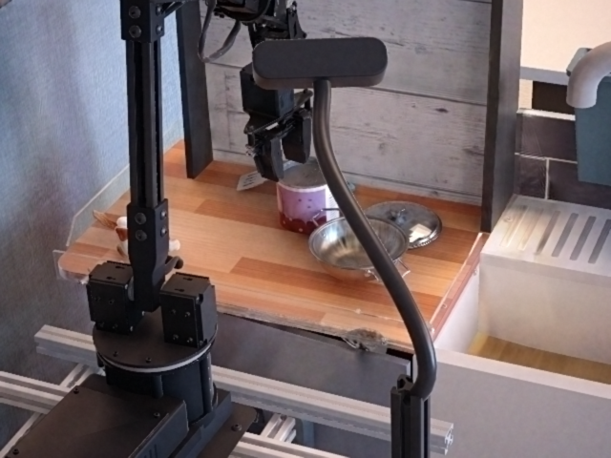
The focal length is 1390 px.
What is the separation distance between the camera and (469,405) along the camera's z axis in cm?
124.5

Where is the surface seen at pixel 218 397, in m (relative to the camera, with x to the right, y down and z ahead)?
(-0.072, 0.139, 1.148)

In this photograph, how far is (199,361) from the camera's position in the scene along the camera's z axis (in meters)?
1.083

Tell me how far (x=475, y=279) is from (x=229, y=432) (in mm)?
339

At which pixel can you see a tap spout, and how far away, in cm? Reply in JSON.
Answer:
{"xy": [592, 72], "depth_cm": 123.8}

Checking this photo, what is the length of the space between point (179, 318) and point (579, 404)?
365 millimetres

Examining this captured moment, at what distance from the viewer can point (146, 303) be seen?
1078 millimetres

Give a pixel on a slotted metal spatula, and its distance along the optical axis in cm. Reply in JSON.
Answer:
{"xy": [244, 182], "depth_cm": 148.3}

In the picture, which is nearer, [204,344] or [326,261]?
[204,344]

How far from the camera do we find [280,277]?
1336 mm

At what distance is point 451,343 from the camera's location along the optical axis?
4.320 ft

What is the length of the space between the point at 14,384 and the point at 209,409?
20.5 centimetres

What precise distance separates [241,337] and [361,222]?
49.4 cm

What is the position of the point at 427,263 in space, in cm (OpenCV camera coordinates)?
(11.8, 3.4, 134.4)

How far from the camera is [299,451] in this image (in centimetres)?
112.3

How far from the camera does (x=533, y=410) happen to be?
1.218 metres

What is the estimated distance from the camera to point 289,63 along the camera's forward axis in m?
0.907

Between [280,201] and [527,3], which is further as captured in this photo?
[527,3]

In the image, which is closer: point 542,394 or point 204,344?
point 204,344
